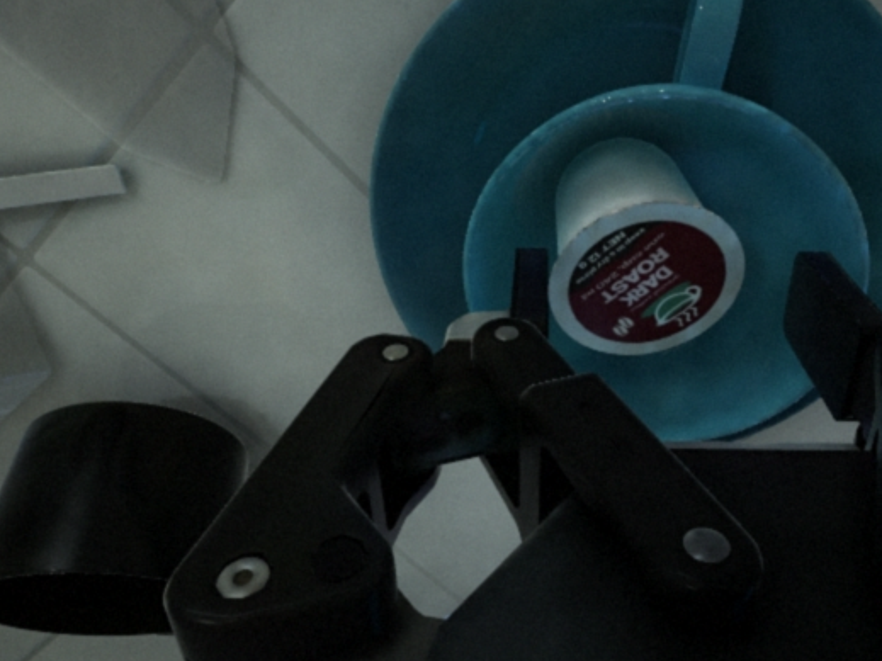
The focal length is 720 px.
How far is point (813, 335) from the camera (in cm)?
15.4
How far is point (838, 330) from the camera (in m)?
0.141
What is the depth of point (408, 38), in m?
0.214
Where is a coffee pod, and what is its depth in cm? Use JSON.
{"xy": [629, 199], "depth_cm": 17.6}
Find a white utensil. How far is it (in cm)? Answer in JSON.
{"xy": [87, 187], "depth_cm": 23.4}
